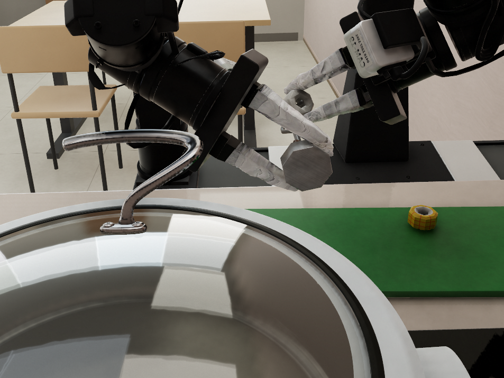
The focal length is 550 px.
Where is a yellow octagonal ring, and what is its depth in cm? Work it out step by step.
Location: (428, 217)
Endpoints: (408, 215), (436, 219)
Size in the image = √((436 - 408)² + (219 - 215)²) = 28 px
Real size ≈ 2.9 cm
Distance from the camera = focal length · real size / size in the image = 550 · 2.9 / 28 = 57.0 cm
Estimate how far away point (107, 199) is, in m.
0.694
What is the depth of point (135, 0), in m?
0.389
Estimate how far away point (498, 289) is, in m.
0.499
